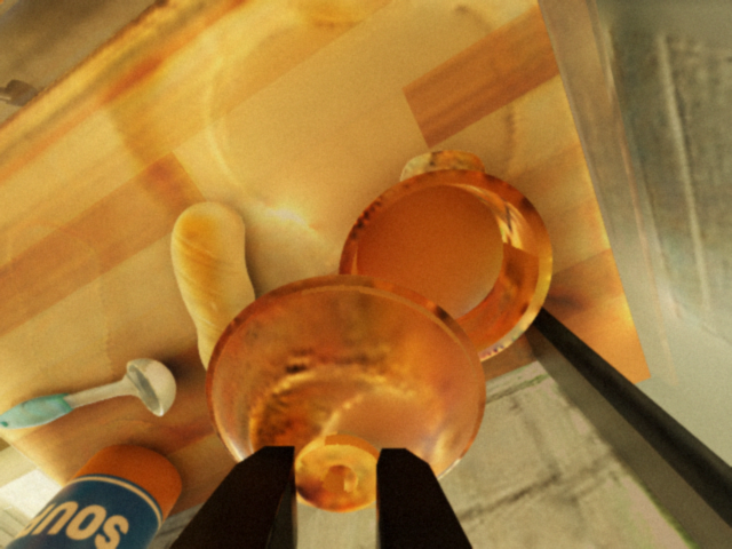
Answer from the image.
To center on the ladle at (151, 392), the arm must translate left.
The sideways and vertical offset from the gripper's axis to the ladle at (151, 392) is 12.5 cm left and 4.0 cm down.
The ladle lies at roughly 18.3 cm from the camera.
